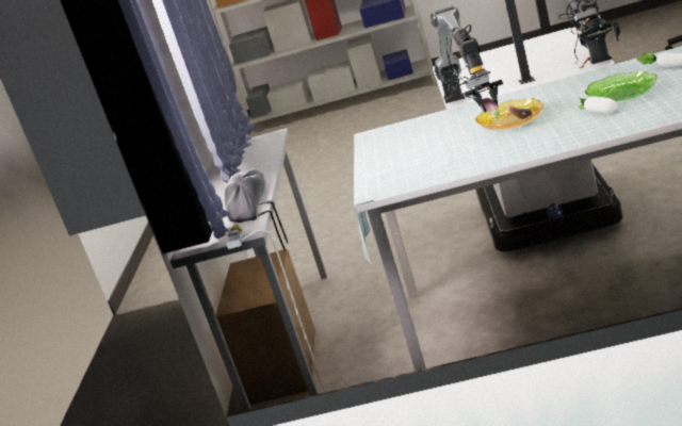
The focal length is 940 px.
Operator: What's the distance from my viewpoint to the white radish near (595, 103)?
A: 6.24 m
B: 3.23 m
Robot: B
Operator: What's the distance from my viewpoint to the green plate near (628, 86)?
A: 3.40 m
B: 5.89 m
C: 1.96 m
D: 1.13 m
Robot: A
Operator: What's the distance from my viewpoint to the point at (197, 312)?
A: 3.41 m
B: 2.09 m
Robot: A
Operator: What's the distance from my viewpoint to the point at (341, 304)?
A: 4.15 m
B: 1.24 m
C: 2.27 m
Robot: A
